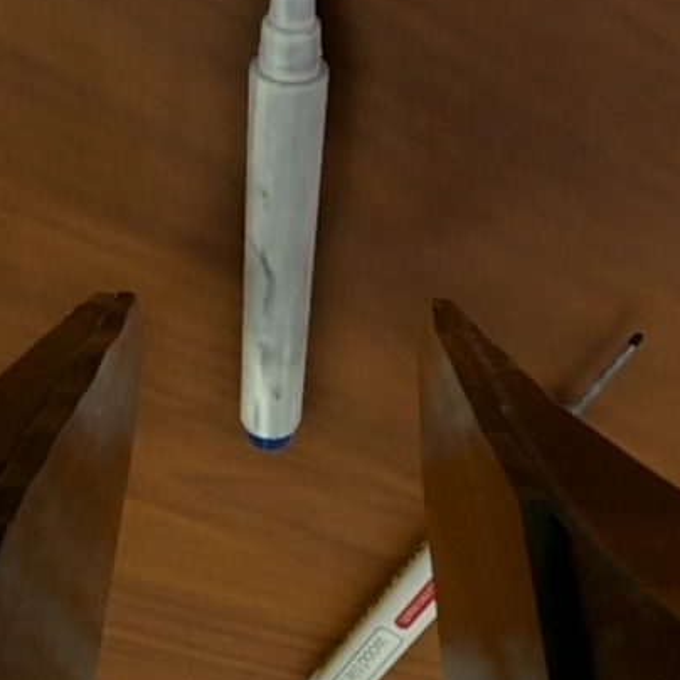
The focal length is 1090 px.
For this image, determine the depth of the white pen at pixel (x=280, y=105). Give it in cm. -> 13.2cm
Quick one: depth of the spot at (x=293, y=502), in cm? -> 20.4cm
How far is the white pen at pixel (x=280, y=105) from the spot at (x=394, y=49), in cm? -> 1.8cm
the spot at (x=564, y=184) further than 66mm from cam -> yes
